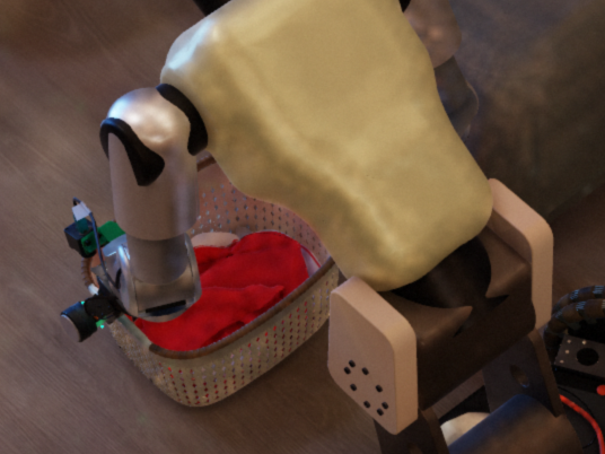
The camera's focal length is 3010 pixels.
nearer of the spot at [236, 147] and the spot at [256, 352]: The spot at [236, 147].
the spot at [303, 430] z-depth: 11.8ft.
the spot at [93, 80] depth: 12.9ft.
depth to the spot at [288, 410]: 11.8ft.
the spot at [151, 412] depth estimate: 11.8ft.
